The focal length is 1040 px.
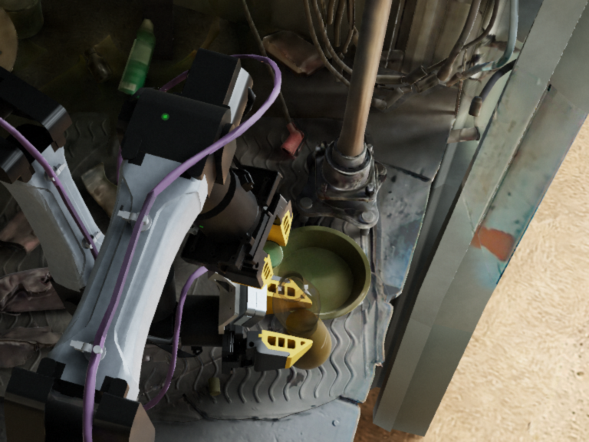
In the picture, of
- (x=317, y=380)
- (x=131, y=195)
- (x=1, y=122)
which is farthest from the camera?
(x=317, y=380)

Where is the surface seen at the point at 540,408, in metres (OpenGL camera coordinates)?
(0.568, -0.433, -2.413)

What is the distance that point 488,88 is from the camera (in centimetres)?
136.4

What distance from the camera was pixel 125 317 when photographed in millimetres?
732

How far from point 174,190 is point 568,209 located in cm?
210.9

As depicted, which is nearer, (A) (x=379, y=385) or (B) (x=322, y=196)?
(B) (x=322, y=196)

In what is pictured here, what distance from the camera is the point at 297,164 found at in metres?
1.416

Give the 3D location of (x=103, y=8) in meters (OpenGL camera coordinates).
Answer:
(-0.284, 0.315, -1.552)

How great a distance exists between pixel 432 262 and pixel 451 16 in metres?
0.489

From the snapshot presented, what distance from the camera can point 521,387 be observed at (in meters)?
2.437

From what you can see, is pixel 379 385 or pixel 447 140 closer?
pixel 447 140

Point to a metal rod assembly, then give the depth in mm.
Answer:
(341,183), 1308 mm

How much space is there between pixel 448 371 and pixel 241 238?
1218mm

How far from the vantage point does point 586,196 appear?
2745mm

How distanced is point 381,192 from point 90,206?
1.265 feet

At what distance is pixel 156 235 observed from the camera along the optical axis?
0.756 metres

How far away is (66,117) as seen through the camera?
101.8cm

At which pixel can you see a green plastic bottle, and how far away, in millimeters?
(139, 65), 1440 millimeters

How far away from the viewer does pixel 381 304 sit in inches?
51.42
